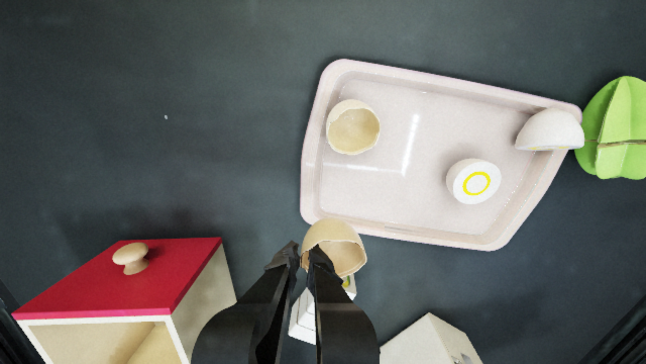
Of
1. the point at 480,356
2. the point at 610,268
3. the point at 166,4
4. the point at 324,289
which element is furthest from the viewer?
the point at 480,356

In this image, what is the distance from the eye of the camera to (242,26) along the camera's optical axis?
0.169m

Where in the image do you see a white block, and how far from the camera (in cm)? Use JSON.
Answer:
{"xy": [303, 316], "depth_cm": 24.3}

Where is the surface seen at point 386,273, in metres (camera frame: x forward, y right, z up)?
(0.267, 0.074, -0.108)

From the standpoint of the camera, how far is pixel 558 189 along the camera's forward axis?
0.222 metres

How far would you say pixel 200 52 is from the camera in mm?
175

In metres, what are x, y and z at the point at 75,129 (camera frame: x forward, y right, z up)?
(0.200, -0.219, 0.046)

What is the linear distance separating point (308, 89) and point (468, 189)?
0.518ft

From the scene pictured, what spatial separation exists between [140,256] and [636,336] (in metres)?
0.600

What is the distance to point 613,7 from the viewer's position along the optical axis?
163 millimetres

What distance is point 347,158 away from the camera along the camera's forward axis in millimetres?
207

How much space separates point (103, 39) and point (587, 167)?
409 mm

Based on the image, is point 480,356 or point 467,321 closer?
point 467,321

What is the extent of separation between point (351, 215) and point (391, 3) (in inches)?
7.00

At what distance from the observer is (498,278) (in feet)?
0.884

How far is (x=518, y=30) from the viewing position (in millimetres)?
169

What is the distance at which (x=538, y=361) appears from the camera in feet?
1.102

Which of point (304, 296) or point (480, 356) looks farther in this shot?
point (480, 356)
